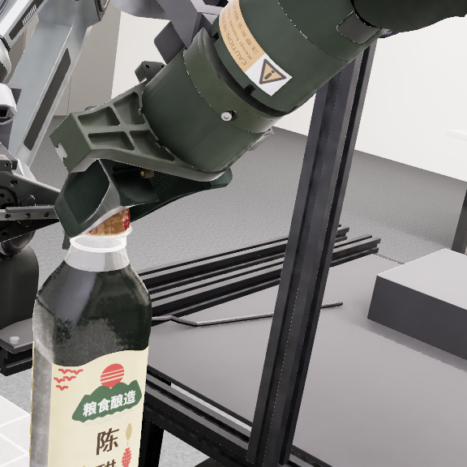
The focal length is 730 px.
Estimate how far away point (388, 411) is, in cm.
81.6
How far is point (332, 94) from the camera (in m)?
0.590
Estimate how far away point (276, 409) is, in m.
0.658
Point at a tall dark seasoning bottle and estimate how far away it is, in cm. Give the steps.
Location: (86, 393)
Edges: (33, 344), (148, 348)
Size in the image = sqrt((148 - 33)^2 + (348 - 344)^2) = 115 px
Physical size: about 6.7 cm
Distance = focal length * physical size / size in the image = 730 * 6.7 / 115 = 42.5 cm
